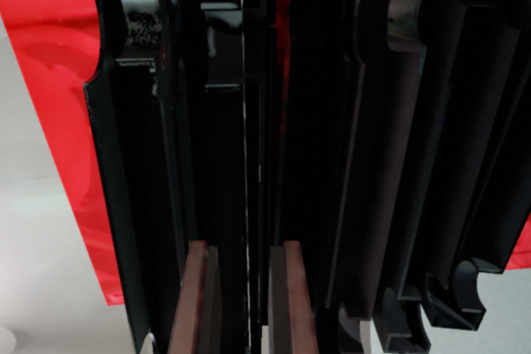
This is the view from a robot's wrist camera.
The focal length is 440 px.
To reach the spot at pixel (312, 63), the hand has to go right.
From the fingertips, the distance to the black plastic holder at (301, 136) comes to 97 millimeters.
The lateral move that lines the hand up with the spot at pixel (414, 5) is 62 millimeters right.
The forward offset of the spot at pixel (312, 63) from the gripper's fingertips along the gripper's axis is 100 millimeters.
The side offset from the fingertips to the spot at pixel (464, 277) works out to 105 millimeters right.
